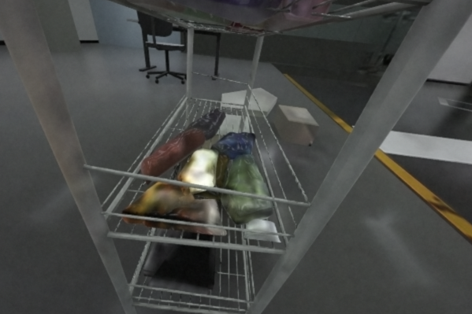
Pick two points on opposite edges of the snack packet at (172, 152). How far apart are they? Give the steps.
Physical size ≈ 4.6 cm
Opposite edges: (165, 143), (179, 162)
Size in pixels = √((179 - 165)² + (162 - 143)²) = 24 px
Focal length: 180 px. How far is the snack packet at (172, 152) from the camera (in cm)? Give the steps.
Depth = focal length · physical size / size in pixels = 180 · 4.6 / 24 = 34.5 cm
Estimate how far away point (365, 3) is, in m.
0.129
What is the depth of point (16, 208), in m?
0.723
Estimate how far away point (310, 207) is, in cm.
19.9
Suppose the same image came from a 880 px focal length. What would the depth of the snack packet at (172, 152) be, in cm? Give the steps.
Depth = focal length · physical size / size in pixels = 880 · 4.6 / 24 = 168.7 cm
